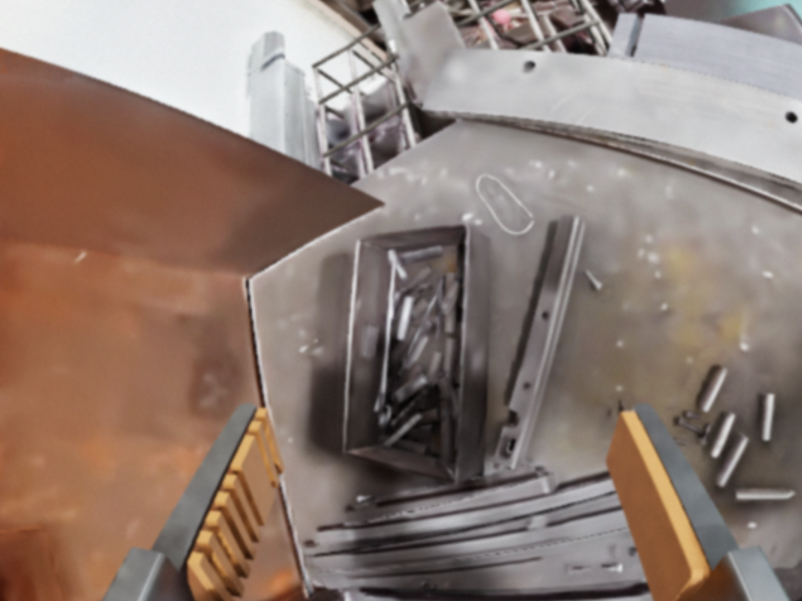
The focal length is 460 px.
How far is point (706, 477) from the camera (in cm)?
26.1
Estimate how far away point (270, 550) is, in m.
0.389
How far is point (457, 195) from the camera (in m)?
0.355
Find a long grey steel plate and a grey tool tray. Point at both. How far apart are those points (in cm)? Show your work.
Long grey steel plate: at (714, 117), depth ≈ 24.3 cm
Grey tool tray: at (474, 313), depth ≈ 31.6 cm
Difference in the image plane ≈ 21.2 cm
Depth difference = 31.6 − 24.3 = 7.3 cm
Straight-line distance = √(difference in the image plane² + depth difference²) = √(21.2² + 7.3²) = 22.4 cm
